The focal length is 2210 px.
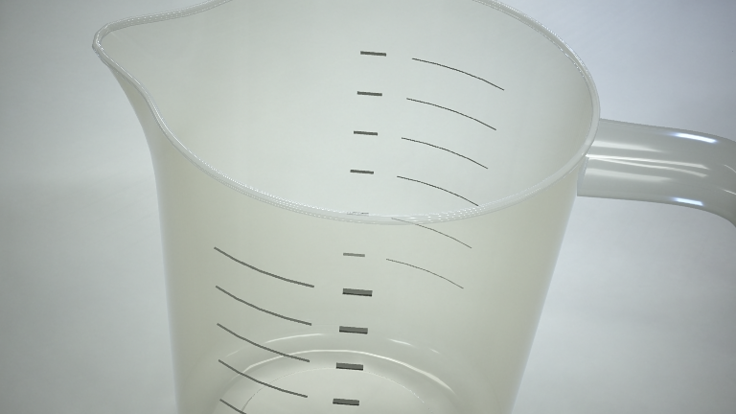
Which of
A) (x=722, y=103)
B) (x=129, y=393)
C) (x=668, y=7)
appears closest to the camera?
(x=129, y=393)

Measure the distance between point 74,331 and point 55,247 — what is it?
3.0 centimetres

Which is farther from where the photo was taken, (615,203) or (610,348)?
(615,203)

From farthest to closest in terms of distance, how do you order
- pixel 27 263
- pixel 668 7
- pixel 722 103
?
pixel 668 7
pixel 722 103
pixel 27 263

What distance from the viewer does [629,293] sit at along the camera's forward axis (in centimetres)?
49.8

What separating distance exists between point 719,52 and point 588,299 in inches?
4.66

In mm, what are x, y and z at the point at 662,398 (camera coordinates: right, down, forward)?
(63, 41, 469)

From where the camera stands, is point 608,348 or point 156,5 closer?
point 608,348

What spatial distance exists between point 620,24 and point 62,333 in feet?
0.644

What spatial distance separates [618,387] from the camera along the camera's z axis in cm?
47.1

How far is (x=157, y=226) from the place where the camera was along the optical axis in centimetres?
50.4

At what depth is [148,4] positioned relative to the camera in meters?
0.582

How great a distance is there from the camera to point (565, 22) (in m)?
0.592

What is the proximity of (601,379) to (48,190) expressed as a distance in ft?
0.448

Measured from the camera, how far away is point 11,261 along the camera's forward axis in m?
0.489

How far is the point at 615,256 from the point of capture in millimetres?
509

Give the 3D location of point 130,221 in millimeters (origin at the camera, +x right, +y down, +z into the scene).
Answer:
(-54, 3, 505)

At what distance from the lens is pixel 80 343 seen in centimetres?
46.8

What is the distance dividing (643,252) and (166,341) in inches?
4.54

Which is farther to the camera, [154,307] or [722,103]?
[722,103]

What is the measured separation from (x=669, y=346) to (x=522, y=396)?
0.127 ft

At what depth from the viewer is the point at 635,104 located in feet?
1.843

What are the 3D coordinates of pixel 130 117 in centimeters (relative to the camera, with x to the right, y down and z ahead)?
(-5.8, -2.2, 53.9)
